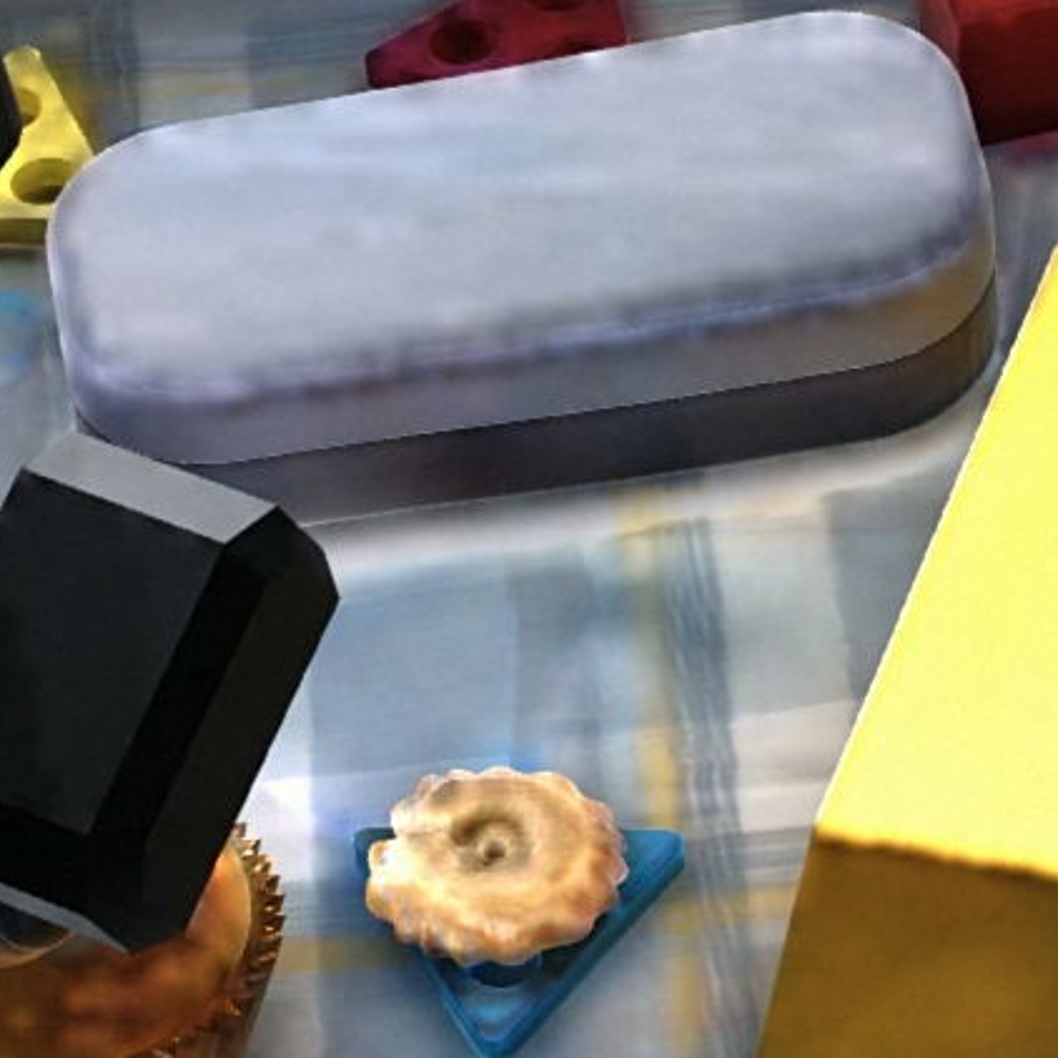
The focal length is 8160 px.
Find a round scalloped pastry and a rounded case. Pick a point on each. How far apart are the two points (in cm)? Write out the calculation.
Round scalloped pastry: at (532, 833), depth ≈ 130.2 cm
Rounded case: at (287, 314), depth ≈ 136.4 cm
Offset across the image ≈ 9.2 cm
Depth offset = 136.4 − 130.2 = 6.2 cm
Total distance = √(offset across the image² + depth offset²) = √(9.2² + 6.2²) = 11.1 cm
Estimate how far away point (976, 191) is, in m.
1.375
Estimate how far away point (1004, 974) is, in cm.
125.5
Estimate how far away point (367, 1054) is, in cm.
128.9
